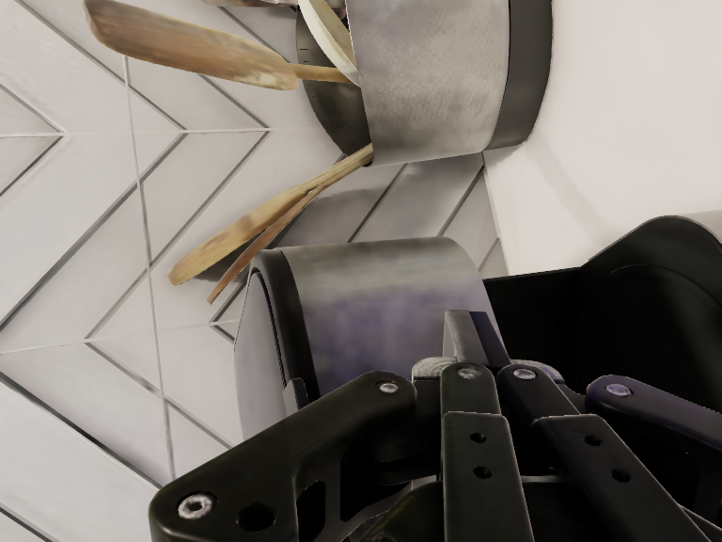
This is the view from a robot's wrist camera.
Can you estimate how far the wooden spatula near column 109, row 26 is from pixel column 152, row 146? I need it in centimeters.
approx. 13 cm
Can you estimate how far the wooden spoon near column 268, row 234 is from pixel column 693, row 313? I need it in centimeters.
approx. 25 cm
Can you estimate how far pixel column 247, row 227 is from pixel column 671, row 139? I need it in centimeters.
approx. 27 cm
